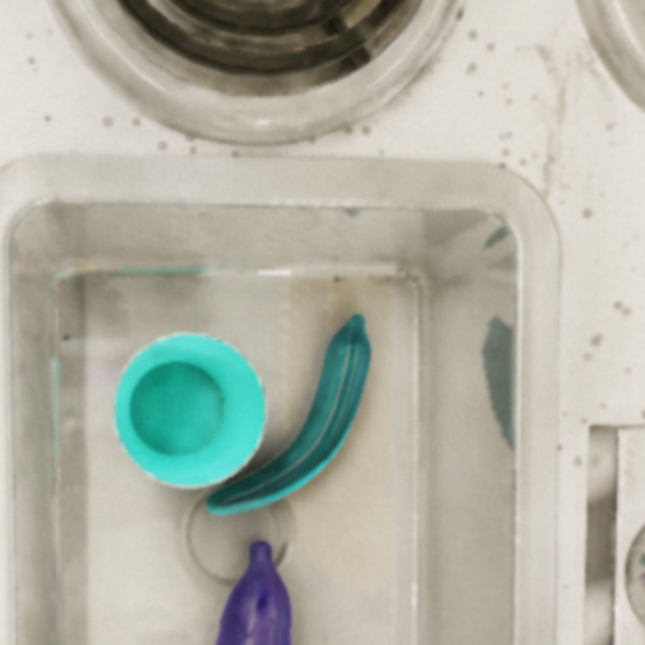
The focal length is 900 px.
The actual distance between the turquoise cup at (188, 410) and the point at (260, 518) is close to 5.0 centimeters.
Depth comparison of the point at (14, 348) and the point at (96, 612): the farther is the point at (96, 612).
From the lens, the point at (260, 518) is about 34.2 centimeters away.
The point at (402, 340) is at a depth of 36.0 centimeters.
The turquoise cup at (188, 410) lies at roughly 33.6 centimeters from the camera.
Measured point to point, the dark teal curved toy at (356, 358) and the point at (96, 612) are 13.7 centimeters apart.
